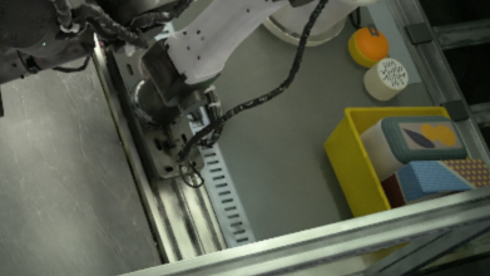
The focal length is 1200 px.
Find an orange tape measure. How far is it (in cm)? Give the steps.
Pixel: (374, 47)
Endpoints: (349, 50), (375, 28)
Span in the image = sqrt((375 - 349)**2 + (50 - 28)**2) = 34 px
Actual span ~ 5.1 cm
Depth = focal length * actual span / span in the image = 1200 * 5.1 / 34 = 180.0 cm
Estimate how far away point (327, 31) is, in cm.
176.6
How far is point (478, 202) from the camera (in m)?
1.219
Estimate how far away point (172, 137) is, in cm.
153.6
